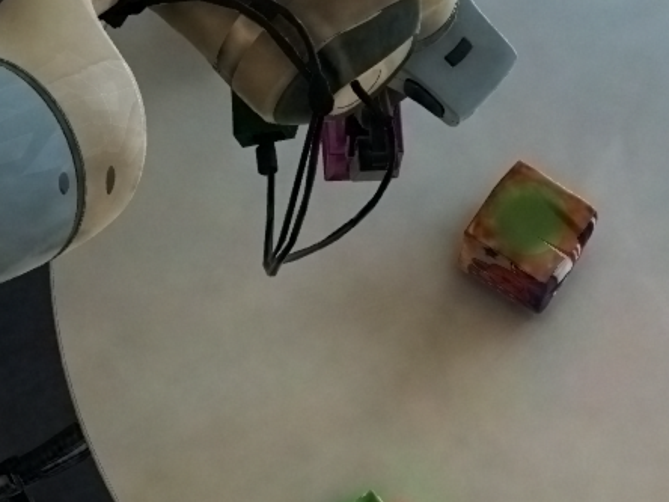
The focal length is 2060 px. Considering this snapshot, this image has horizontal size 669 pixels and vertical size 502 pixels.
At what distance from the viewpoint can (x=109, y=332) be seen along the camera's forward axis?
5.380ft

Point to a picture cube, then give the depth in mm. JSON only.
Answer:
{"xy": [508, 237], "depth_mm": 1609}

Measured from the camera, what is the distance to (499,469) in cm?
162.7

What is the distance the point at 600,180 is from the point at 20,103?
0.83 metres

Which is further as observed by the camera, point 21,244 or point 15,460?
point 15,460

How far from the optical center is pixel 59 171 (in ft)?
3.21

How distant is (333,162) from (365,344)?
21.6 cm

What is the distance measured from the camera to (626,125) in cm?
173.8

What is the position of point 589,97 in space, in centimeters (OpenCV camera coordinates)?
(21.4, -12.9, 174.5)

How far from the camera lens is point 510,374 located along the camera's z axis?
5.428 ft

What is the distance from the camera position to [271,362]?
5.387 ft

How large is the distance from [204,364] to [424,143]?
10.41 inches

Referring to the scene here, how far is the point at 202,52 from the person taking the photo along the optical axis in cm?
121.3

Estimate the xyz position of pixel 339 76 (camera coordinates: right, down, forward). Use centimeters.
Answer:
(0.3, -10.0, 118.0)

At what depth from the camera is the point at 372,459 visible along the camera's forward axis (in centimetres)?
162.2

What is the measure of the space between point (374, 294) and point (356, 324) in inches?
1.17
